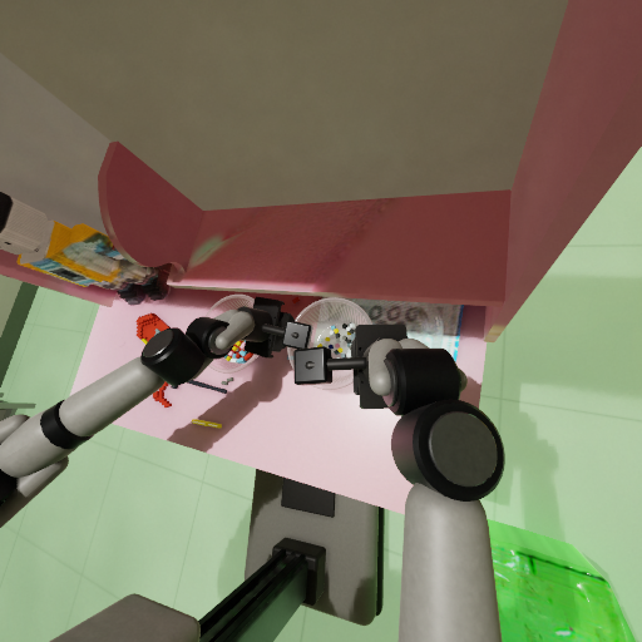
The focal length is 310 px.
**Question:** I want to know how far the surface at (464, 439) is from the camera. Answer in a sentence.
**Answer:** That's 20.7 centimeters.

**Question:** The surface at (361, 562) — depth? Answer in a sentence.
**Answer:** The surface at (361, 562) sits about 98.2 centimeters away.

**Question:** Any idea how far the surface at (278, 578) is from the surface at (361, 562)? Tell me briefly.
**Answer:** 29.3 centimeters or so.

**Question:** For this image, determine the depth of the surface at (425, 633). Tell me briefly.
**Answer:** Depth: 17.7 centimeters.

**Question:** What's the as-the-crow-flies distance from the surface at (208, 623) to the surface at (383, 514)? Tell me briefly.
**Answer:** 62.1 centimeters

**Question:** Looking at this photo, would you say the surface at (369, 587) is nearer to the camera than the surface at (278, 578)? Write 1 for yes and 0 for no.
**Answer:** 0

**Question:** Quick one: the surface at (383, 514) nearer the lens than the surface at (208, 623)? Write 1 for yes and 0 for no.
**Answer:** 0

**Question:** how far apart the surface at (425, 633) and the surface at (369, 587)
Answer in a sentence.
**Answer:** They're about 102.3 centimeters apart.

